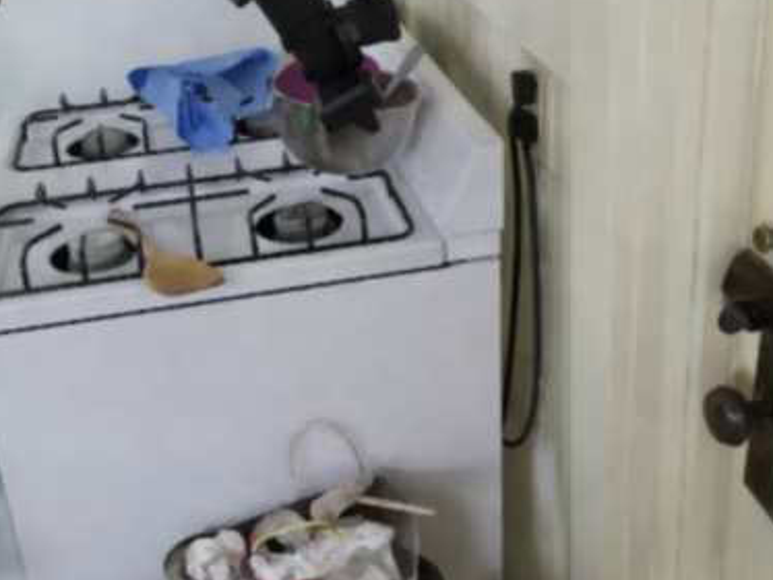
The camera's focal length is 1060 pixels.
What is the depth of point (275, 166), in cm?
131.0
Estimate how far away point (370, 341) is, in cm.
112.8
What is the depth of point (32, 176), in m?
1.33
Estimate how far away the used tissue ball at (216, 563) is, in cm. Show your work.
True size: about 5.6 cm
Edges: (186, 563), (241, 563)
Size in pixels = 241 - 186 = 55 px
Depth = focal length * true size / size in pixels = 1060 * 5.6 / 55 = 107.9 cm
